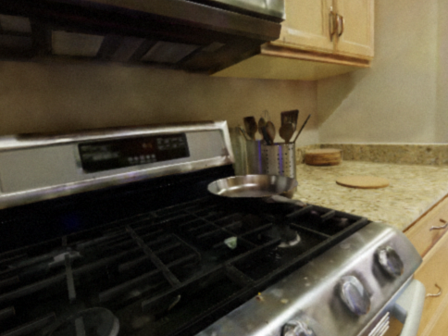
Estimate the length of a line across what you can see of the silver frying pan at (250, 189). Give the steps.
Real size ≈ 22.9 cm
Edge pixels: (211, 196), (295, 190)
Apparent size = sqrt((295 - 211)^2 + (196 - 190)^2) = 84 px
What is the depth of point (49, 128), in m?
0.696
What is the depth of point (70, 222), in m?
0.613
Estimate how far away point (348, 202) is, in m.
0.687
